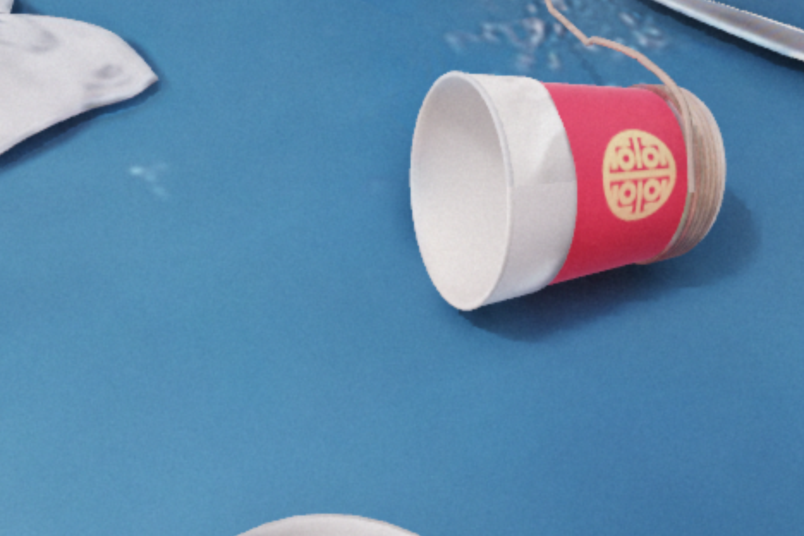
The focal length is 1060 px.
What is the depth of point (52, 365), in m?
0.340
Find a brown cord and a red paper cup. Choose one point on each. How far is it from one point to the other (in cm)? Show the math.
Brown cord: pixel (688, 121), depth ≈ 30.9 cm
Red paper cup: pixel (574, 201), depth ≈ 30.8 cm
Difference in the image plane ≈ 4.1 cm
Depth difference = 30.9 − 30.8 = 0.1 cm
Straight-line distance = √(difference in the image plane² + depth difference²) = √(4.1² + 0.1²) = 4.1 cm
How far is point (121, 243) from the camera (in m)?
0.370
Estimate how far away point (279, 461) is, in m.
0.319
